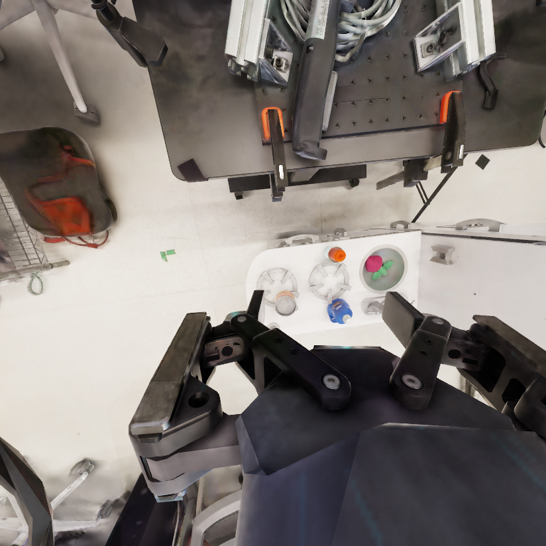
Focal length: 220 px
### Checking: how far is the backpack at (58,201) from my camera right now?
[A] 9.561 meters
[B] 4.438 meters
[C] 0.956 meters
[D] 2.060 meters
[C]

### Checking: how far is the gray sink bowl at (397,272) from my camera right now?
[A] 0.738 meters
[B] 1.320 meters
[A]

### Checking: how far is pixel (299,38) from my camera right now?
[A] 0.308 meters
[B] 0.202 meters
[A]

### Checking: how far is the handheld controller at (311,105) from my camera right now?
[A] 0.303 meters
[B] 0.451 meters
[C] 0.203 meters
[A]

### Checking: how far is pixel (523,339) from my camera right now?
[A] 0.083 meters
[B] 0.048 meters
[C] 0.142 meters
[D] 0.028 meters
[A]

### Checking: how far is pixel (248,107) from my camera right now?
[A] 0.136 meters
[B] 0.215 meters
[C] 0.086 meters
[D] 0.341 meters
[D]

